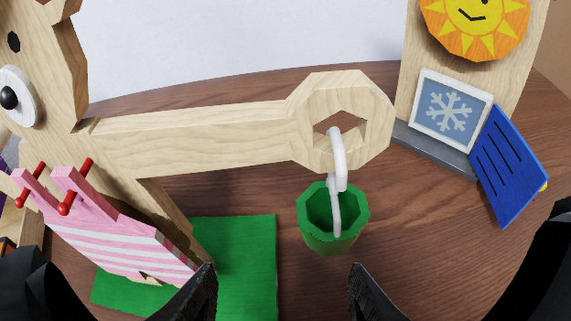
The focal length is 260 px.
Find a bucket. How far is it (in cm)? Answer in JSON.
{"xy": [317, 211], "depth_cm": 16.6}
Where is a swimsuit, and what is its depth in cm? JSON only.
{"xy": [128, 250], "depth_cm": 12.6}
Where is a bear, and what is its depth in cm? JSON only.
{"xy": [29, 6], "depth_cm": 5.1}
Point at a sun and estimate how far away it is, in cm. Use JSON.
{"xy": [471, 1], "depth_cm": 17.6}
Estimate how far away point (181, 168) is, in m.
0.108
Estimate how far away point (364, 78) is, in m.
0.088
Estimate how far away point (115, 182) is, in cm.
11.4
